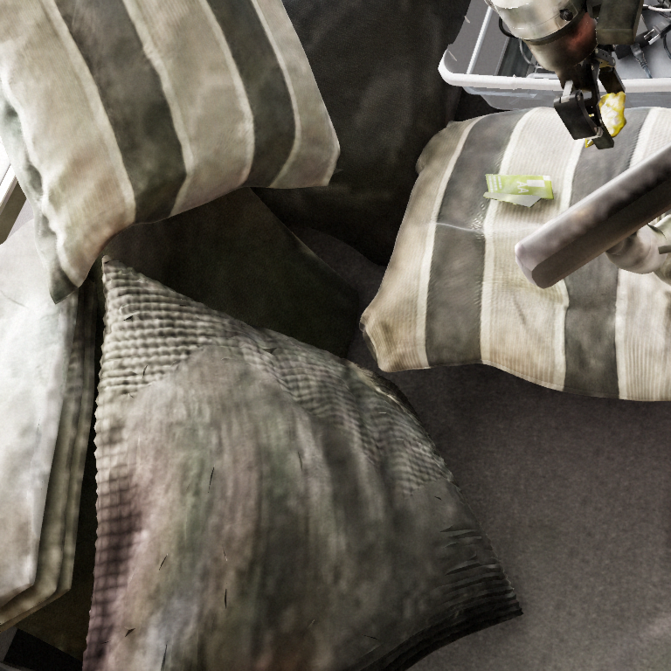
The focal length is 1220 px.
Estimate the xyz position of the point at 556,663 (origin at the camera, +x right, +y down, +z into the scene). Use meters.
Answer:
(0.255, 0.378, 1.412)

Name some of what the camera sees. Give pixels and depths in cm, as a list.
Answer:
- grey ribbed pillow (281,467): 129.2 cm
- green pack (517,188): 149.8 cm

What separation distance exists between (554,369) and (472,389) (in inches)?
9.08

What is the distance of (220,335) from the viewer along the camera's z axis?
1.367m

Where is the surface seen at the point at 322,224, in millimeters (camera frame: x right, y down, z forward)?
(-17, -153, 1690)

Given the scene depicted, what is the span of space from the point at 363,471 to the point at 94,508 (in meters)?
0.335

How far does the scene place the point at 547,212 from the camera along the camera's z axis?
1.485 m

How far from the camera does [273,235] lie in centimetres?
160.5

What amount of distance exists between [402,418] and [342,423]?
118 mm

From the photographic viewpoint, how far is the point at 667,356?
1343mm

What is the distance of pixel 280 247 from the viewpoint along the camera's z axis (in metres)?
1.617

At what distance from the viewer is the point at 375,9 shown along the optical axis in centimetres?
162.5

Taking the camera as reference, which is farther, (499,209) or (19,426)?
(499,209)

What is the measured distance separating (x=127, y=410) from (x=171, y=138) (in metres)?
0.303

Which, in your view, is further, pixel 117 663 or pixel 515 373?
pixel 515 373

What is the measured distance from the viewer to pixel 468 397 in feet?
5.302

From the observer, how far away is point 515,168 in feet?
5.024

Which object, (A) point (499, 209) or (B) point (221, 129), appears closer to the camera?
(B) point (221, 129)
